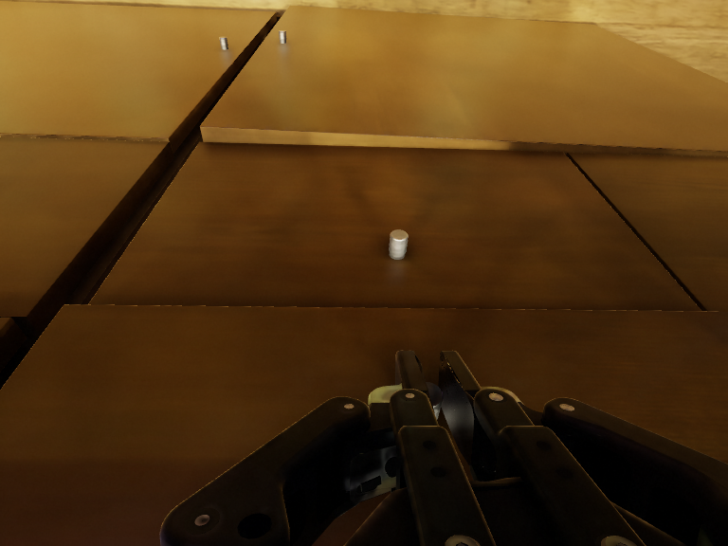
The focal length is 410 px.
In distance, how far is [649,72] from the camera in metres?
0.629

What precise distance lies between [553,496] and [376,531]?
3.3cm

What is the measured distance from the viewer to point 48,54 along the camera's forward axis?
58.7cm

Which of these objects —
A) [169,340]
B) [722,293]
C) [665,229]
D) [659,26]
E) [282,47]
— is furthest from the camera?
[659,26]

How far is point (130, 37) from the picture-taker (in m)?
0.684

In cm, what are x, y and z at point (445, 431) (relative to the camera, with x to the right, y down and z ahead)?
(1.9, 3.7, 9.6)

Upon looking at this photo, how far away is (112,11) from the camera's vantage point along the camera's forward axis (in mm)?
850

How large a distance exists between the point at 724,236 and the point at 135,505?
38.8 centimetres

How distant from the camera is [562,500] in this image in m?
0.075

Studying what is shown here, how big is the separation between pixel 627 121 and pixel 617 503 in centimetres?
46.8

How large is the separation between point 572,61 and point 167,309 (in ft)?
2.365

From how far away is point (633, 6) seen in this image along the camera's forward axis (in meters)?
0.944

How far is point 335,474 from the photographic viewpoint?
0.113 meters

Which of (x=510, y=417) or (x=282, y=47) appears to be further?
(x=282, y=47)

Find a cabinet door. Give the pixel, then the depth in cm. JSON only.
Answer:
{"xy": [68, 47], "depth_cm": 61.9}

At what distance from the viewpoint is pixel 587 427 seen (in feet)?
0.352

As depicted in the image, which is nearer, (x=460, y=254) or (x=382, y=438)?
(x=382, y=438)

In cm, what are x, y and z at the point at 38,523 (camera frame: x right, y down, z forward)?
(-10.5, 8.1, 13.2)
